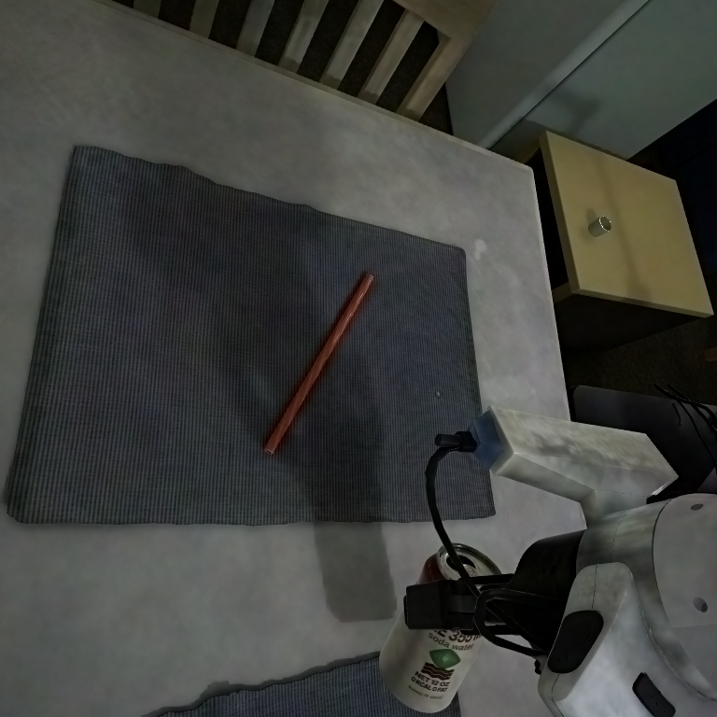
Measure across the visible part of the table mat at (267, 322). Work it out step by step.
Actual size ≈ 32.9 cm
Endpoints: (231, 524), (289, 202)
Size in pixels = √((289 − 231)² + (524 − 202)²) = 327 px
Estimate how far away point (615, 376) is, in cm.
199.4
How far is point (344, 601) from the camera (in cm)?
48.2
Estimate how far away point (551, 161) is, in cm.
149.7
